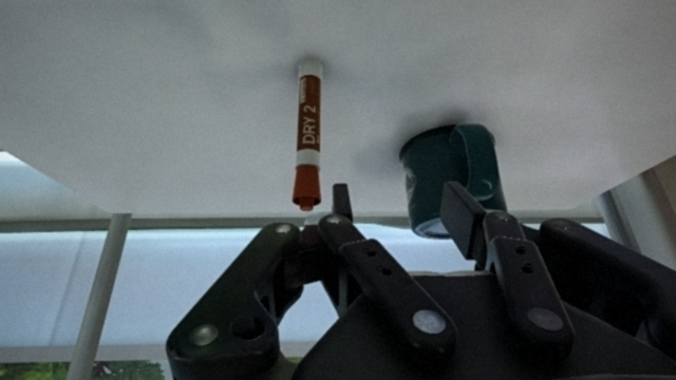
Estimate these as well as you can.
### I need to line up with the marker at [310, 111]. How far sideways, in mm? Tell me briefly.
Looks like 45 mm to the left.

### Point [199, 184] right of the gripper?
no

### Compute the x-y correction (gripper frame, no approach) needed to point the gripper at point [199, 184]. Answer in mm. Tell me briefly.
Shift 206 mm to the left and 97 mm down.

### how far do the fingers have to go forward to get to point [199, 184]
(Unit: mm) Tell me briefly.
273 mm more.

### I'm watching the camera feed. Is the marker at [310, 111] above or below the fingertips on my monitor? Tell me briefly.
In the frame, the marker at [310, 111] is above the fingertips.

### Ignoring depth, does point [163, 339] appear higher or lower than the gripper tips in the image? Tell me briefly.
In the image, point [163, 339] appears lower than the gripper tips.

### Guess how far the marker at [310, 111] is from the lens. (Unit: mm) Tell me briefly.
Its depth is about 235 mm.

